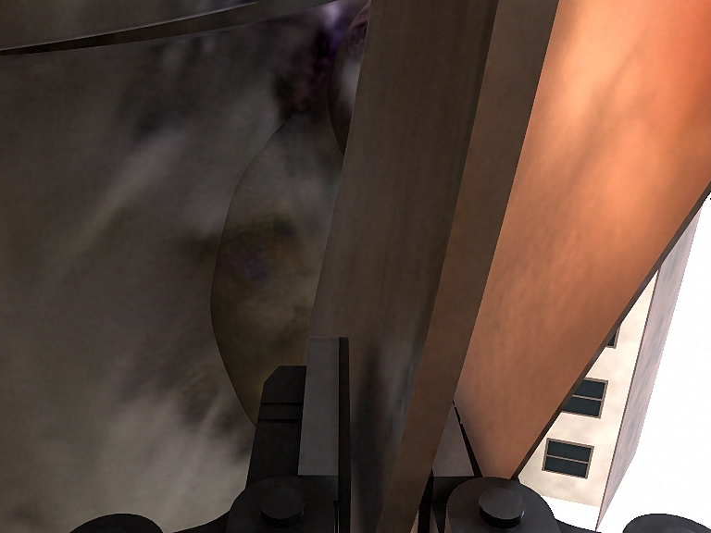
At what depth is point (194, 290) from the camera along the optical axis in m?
0.486

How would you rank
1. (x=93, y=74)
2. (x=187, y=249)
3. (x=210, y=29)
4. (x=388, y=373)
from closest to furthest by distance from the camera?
(x=388, y=373), (x=93, y=74), (x=210, y=29), (x=187, y=249)

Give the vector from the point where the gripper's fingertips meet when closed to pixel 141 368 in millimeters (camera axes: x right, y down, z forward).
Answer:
(-159, 51, 389)

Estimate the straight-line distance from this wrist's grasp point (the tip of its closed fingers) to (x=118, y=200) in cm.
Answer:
34.8

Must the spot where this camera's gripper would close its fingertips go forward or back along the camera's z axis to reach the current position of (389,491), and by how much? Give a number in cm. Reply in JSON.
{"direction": "back", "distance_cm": 3.2}

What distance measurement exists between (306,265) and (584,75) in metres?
0.417

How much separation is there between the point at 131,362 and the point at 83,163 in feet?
0.527

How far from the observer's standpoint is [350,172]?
0.635 feet

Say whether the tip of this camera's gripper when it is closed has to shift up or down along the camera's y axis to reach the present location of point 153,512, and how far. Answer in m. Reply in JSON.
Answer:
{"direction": "down", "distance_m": 0.188}

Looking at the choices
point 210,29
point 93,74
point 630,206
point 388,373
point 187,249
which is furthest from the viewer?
point 187,249

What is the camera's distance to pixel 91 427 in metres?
0.529

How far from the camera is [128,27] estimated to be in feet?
1.250

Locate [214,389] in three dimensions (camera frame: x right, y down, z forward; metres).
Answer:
(-0.110, 0.095, 0.544)

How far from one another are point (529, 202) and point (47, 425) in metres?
0.512

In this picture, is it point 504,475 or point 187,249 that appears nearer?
point 504,475

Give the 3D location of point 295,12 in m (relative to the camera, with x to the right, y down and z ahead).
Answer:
(-0.038, -0.159, 0.440)

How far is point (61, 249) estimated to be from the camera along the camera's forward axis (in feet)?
1.427

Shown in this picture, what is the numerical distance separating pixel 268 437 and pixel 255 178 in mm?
375

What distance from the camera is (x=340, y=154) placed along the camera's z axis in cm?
49.0

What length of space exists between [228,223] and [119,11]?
0.493ft

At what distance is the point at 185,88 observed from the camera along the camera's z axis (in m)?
0.408

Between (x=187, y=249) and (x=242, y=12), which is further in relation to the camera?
(x=187, y=249)

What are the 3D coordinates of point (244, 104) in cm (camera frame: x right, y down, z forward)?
(-6.9, -10.1, 43.3)

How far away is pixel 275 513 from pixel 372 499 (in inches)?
0.89

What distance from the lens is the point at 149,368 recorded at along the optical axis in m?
0.510

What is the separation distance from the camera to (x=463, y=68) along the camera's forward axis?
0.064 meters

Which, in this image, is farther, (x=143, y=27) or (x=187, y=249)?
(x=187, y=249)
